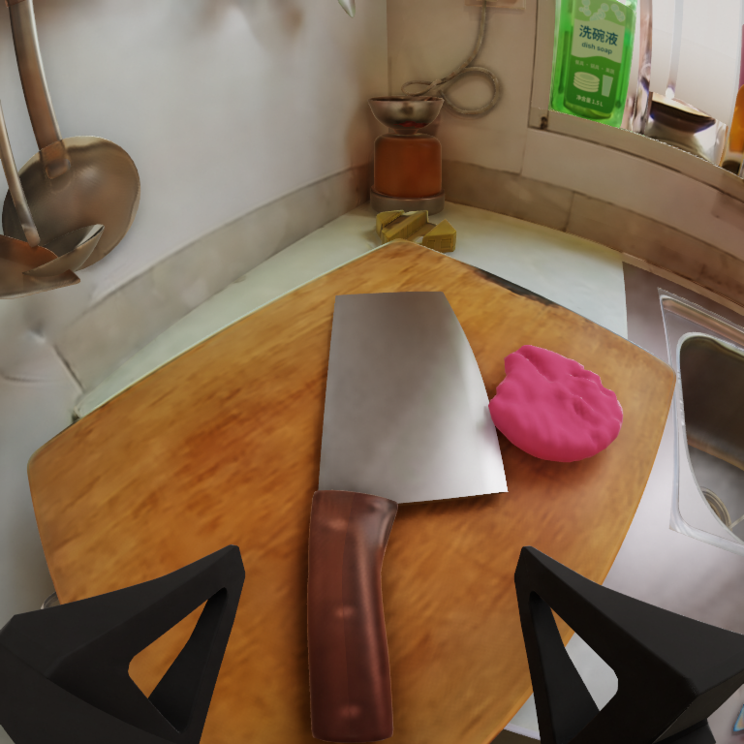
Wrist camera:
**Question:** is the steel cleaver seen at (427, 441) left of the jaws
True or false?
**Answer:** false

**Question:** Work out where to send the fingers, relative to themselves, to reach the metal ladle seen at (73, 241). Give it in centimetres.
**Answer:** left by 22.7cm / up by 12.7cm / forward by 11.9cm

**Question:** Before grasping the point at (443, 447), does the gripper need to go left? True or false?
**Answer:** false

